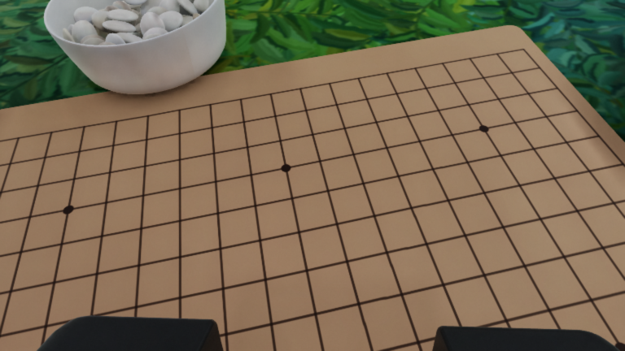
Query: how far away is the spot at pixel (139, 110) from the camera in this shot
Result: 11.3 inches
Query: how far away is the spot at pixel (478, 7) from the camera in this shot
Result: 13.9 inches
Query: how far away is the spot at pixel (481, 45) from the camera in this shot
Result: 12.5 inches
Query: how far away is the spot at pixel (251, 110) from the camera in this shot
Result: 11.2 inches
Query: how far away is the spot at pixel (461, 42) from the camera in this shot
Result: 12.6 inches
